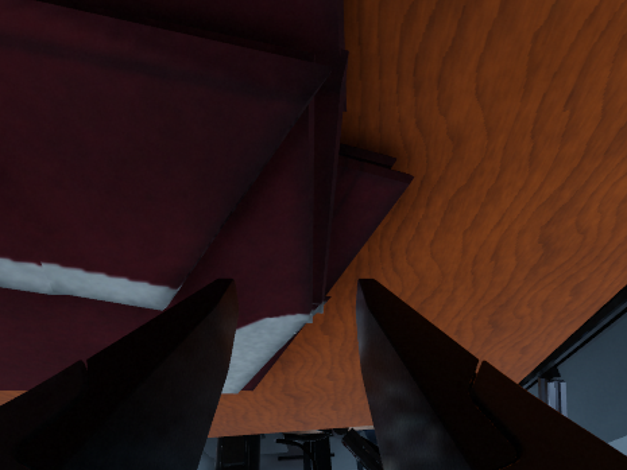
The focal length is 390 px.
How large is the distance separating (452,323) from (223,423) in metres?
0.198

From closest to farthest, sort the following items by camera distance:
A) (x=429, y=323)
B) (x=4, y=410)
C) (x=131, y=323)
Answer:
1. (x=4, y=410)
2. (x=429, y=323)
3. (x=131, y=323)

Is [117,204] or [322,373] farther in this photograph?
[322,373]

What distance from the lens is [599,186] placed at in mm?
116

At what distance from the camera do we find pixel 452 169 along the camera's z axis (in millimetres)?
107

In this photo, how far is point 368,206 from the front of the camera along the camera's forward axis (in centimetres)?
10.4

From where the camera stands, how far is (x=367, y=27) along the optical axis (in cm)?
7.7

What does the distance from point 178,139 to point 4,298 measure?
0.277ft

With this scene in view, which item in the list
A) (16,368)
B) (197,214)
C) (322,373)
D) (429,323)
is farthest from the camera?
(322,373)

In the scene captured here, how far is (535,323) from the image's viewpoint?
0.618 feet

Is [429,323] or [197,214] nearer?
[429,323]

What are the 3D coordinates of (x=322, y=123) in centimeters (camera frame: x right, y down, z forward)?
(0.2, -2.2, 7.9)

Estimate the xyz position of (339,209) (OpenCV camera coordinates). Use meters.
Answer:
(0.007, -0.007, 0.105)

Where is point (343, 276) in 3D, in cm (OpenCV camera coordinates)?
(1.1, 1.5, 14.7)

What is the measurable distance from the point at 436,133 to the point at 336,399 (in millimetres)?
214

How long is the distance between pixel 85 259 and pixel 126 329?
0.150 ft

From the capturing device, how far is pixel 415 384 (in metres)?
0.047

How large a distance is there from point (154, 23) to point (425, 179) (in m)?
0.076

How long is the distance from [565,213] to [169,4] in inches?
4.89

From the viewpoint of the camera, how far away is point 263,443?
1.954 ft

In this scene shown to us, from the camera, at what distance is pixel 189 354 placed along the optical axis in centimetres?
6.0

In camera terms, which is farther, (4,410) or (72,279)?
(72,279)

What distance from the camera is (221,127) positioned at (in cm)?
6.8
